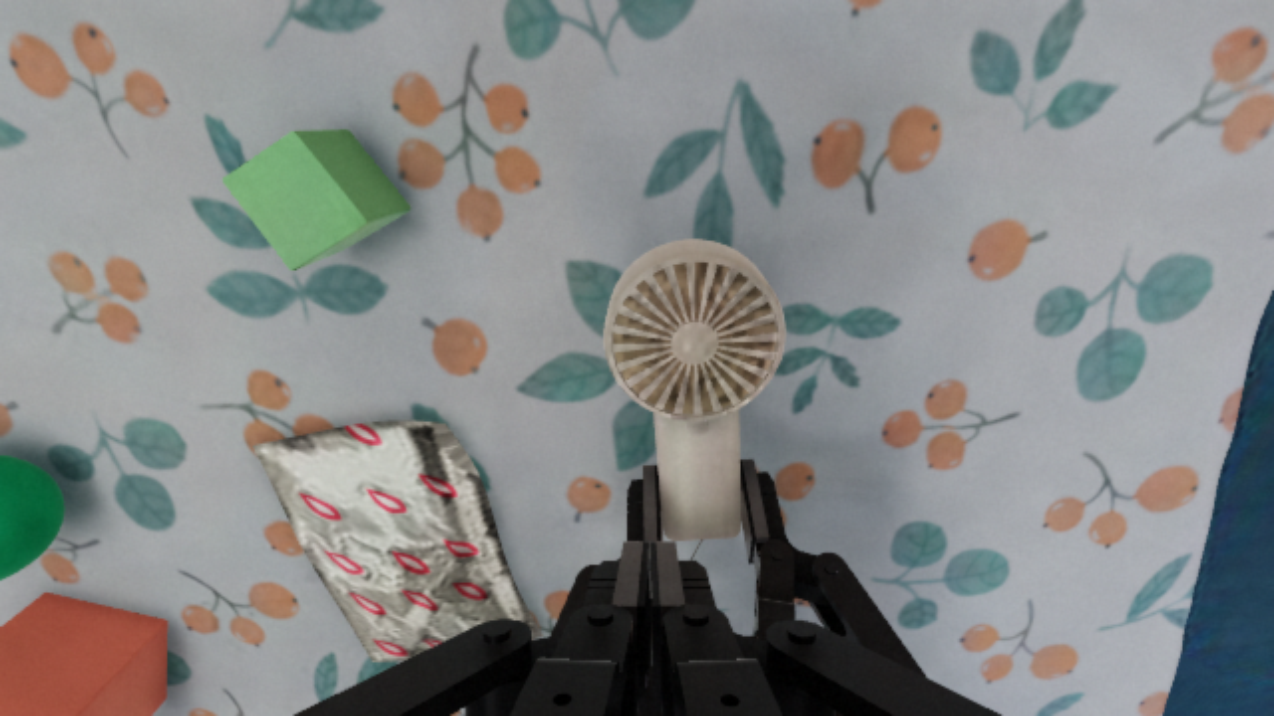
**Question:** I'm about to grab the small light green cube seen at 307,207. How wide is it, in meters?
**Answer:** 0.050 meters

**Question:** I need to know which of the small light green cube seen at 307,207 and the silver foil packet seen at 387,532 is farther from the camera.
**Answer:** the silver foil packet

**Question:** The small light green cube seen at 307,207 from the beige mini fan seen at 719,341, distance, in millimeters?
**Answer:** 153 millimeters

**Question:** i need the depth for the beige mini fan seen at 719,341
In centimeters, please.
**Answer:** 19.7 centimeters

